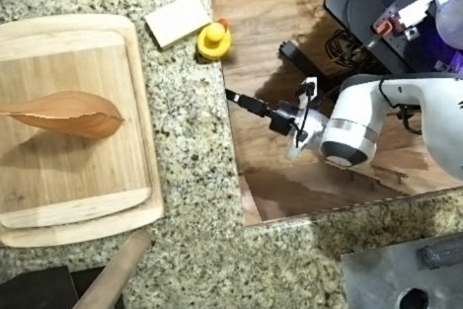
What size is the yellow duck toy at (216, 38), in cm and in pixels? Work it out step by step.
Physical size ≈ 7.3 cm
Endpoints: (198, 49), (229, 32)
Apparent size = √((229 - 198)² + (49 - 32)²) = 35 px
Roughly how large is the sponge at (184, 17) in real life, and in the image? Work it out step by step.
Physical size ≈ 11.3 cm
Endpoints: (153, 33), (203, 8)
Apparent size = √((203 - 153)² + (33 - 8)²) = 56 px
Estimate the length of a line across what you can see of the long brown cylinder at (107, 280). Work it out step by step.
Physical size ≈ 4.3 cm
Endpoints: (99, 274), (122, 291)
Apparent size = √((122 - 99)² + (291 - 274)²) = 29 px
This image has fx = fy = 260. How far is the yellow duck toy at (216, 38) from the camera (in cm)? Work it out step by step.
Distance = focal length × physical size / apparent size = 260 × 7.3 / 35 = 54.2 cm
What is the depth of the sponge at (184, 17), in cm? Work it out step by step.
Distance = focal length × physical size / apparent size = 260 × 11.3 / 56 = 52.5 cm
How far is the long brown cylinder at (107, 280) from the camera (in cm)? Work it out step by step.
Distance = focal length × physical size / apparent size = 260 × 4.3 / 29 = 38.6 cm
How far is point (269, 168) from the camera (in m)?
1.44
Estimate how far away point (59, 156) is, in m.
0.51
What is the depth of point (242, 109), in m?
1.42
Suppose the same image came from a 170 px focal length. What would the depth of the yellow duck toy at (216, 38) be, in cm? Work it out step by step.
Distance = focal length × physical size / apparent size = 170 × 7.3 / 35 = 35.5 cm
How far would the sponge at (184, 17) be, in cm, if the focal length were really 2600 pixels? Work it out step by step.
Distance = focal length × physical size / apparent size = 2600 × 11.3 / 56 = 524.6 cm
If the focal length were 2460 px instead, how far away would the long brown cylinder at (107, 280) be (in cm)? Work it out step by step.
Distance = focal length × physical size / apparent size = 2460 × 4.3 / 29 = 364.8 cm
